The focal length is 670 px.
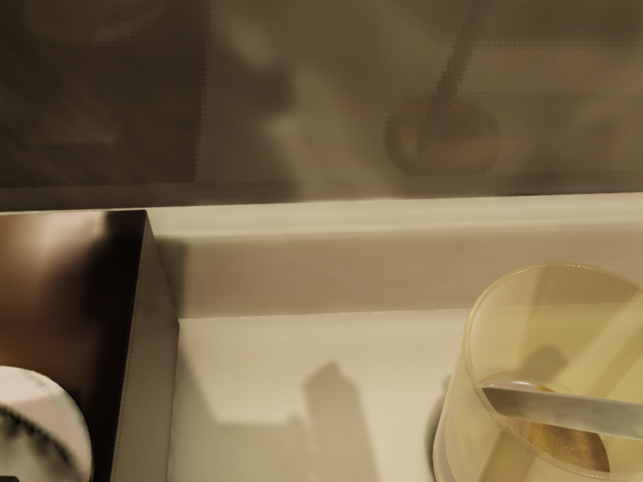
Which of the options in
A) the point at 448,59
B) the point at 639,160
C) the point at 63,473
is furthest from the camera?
the point at 639,160

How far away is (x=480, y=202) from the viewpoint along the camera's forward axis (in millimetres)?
273

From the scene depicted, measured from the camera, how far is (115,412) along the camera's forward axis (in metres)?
0.193

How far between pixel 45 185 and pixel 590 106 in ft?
0.671

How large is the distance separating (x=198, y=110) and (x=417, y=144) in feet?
0.266

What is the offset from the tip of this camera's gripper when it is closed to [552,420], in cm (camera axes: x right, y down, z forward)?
(7.7, 1.5, 11.1)

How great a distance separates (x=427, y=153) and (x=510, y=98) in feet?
0.118

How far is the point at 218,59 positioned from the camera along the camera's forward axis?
217mm

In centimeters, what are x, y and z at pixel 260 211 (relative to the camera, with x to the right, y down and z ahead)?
(-2.4, -1.2, 26.9)

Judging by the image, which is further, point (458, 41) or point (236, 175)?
point (236, 175)

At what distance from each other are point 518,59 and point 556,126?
37 millimetres

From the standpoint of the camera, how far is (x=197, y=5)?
0.201 metres

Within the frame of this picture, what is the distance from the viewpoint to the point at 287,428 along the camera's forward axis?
274mm

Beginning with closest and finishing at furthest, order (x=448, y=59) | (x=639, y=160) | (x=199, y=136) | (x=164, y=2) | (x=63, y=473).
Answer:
1. (x=63, y=473)
2. (x=164, y=2)
3. (x=448, y=59)
4. (x=199, y=136)
5. (x=639, y=160)

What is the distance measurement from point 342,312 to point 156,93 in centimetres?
13.5

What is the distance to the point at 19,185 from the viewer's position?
0.256 meters

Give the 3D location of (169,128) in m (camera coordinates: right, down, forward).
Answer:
(-0.054, -0.040, 0.238)

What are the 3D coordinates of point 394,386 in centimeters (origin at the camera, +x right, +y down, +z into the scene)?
(3.1, 6.2, 28.7)

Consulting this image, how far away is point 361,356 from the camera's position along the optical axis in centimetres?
29.6

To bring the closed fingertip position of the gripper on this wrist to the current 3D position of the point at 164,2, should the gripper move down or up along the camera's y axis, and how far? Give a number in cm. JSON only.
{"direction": "up", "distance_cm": 11.4}

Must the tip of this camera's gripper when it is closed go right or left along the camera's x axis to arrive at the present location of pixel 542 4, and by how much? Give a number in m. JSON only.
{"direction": "right", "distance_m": 0.070}

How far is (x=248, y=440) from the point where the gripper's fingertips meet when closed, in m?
0.172

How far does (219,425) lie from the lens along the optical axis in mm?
275

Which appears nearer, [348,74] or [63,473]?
[63,473]

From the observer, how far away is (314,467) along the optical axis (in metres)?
0.264

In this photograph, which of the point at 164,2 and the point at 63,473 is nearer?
the point at 63,473

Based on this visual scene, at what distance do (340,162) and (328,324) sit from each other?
8.5 cm
